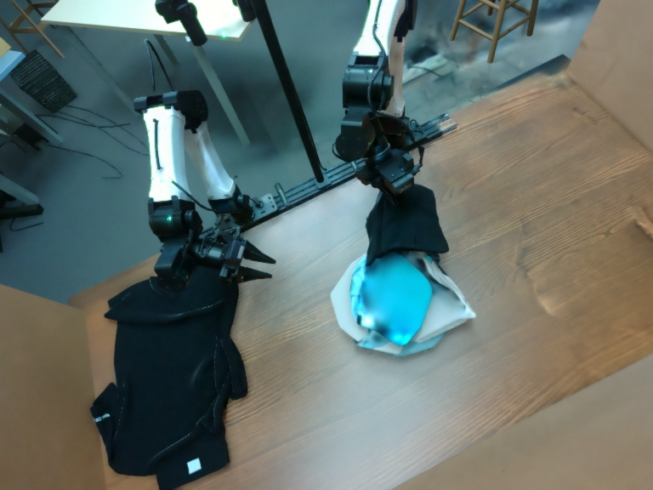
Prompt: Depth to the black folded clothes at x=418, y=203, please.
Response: About 76.9 centimetres.

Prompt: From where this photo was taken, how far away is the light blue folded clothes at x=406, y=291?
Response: Roughly 76.7 centimetres from the viewpoint.

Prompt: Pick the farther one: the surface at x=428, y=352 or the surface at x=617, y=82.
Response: It would be the surface at x=617, y=82.

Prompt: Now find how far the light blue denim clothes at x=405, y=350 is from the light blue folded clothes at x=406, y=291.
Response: Best guess: 13.2 centimetres.

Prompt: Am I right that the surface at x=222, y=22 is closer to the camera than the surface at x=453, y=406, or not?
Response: No

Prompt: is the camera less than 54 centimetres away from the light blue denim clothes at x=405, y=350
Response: No

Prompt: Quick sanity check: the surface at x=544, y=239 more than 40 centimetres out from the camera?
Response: Yes

